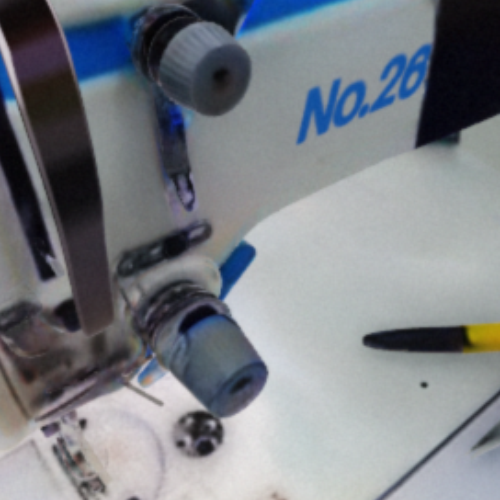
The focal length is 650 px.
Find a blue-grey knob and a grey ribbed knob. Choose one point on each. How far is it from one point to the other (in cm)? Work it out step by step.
Blue-grey knob: pixel (217, 375), depth ≈ 16.4 cm
Grey ribbed knob: pixel (225, 70), depth ≈ 12.3 cm
Difference across the image ≈ 6.8 cm
Depth difference = 16.4 − 12.3 = 4.1 cm
Distance = √(difference across the image² + depth difference²) = √(6.8² + 4.1²) = 7.9 cm
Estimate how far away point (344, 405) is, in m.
0.31
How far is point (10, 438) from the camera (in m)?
0.19
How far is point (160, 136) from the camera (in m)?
0.15
